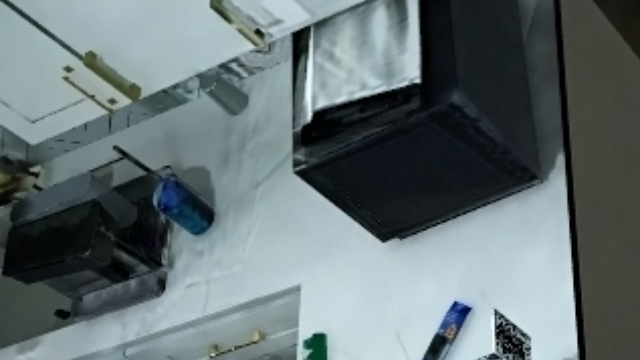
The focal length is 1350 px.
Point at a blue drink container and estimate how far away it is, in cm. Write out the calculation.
Pixel: (168, 193)
Edges: (157, 186), (209, 228)
Span in pixels = √((209 - 157)² + (228 - 186)²) = 67 px
Real span ≈ 15.3 cm
Distance = focal length · real span / span in pixels = 1350 · 15.3 / 67 = 308.3 cm
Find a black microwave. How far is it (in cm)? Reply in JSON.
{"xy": [469, 130], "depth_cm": 246.6}
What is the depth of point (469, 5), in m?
2.61
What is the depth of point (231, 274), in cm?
299.1
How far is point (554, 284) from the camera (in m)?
2.49
